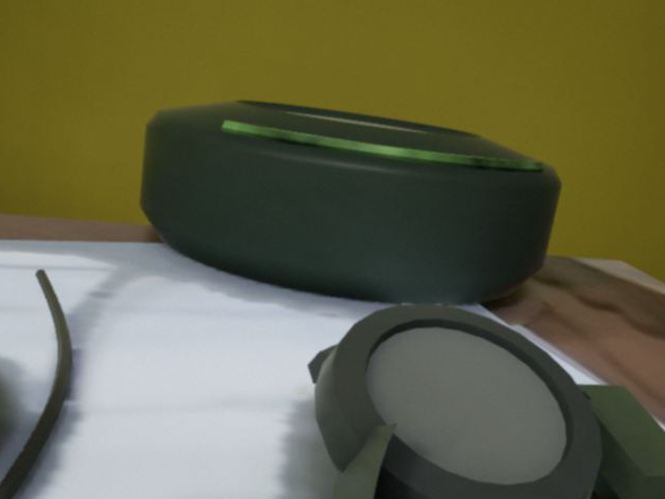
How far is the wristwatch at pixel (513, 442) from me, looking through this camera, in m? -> 0.116
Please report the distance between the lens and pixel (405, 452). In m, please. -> 0.107
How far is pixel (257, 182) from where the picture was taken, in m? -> 0.264
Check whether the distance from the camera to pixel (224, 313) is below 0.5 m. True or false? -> True.
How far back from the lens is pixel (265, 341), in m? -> 0.221
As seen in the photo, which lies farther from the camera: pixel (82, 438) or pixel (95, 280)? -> pixel (95, 280)
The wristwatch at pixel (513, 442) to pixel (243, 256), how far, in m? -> 0.169
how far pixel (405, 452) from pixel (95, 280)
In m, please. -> 0.173
